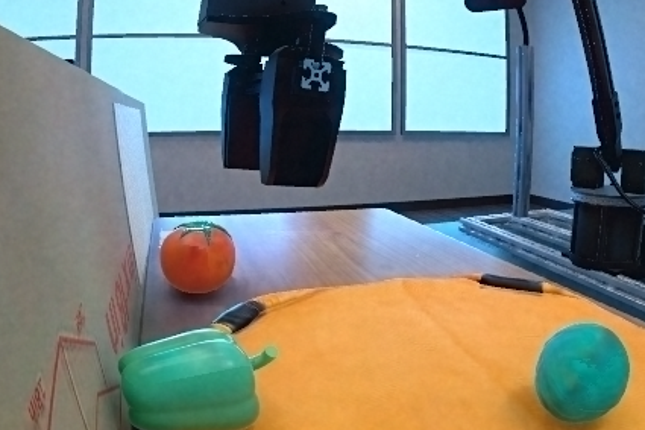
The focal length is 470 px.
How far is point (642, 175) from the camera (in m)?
0.401
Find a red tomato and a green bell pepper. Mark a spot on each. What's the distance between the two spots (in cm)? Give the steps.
Red tomato: pixel (199, 256), depth: about 33.0 cm
Green bell pepper: pixel (208, 392), depth: about 16.4 cm
Offset in the image plane: about 4.4 cm
Depth offset = 33.0 - 16.4 = 16.6 cm
Distance = sqrt(offset in the image plane^2 + depth offset^2) = sqrt(4.4^2 + 16.6^2) = 17.2 cm
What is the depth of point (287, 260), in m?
0.441
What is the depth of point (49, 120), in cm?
15.0
